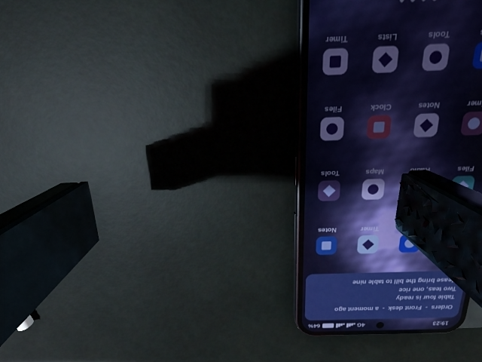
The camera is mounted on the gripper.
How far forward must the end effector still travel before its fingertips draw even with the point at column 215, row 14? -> 33mm
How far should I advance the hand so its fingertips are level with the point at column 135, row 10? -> 33mm
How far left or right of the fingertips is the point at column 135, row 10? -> left 39mm
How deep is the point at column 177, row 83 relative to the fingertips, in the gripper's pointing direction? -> 33mm
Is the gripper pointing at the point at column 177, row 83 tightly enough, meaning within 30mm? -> no
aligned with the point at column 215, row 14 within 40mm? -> no
